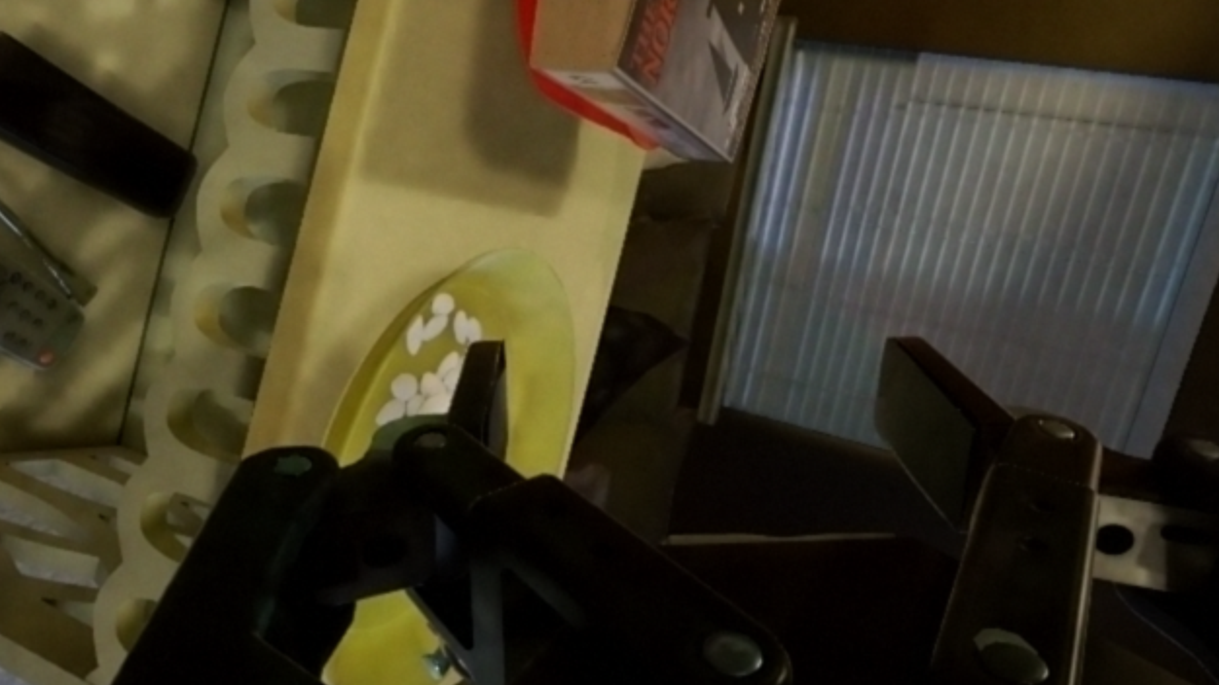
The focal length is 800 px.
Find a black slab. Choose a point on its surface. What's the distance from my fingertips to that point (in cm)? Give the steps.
Where the fingertips would meet: at (687, 360), depth ~ 17.3 cm
Black slab: at (37, 115), depth ~ 46.7 cm
Forward = object depth - fingertip depth = 46.7 - 17.3 = 29.4 cm
Right of the fingertips ~ -33.9 cm
Down from the fingertips ~ -13.0 cm
Straight-line distance = sqrt(forward**2 + right**2 + down**2) = sqrt(29.4**2 + (-33.9)**2 + (-13.0)**2) = 46.7 cm
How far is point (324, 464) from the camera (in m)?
0.11
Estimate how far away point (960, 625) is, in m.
0.08
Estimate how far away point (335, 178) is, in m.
0.24
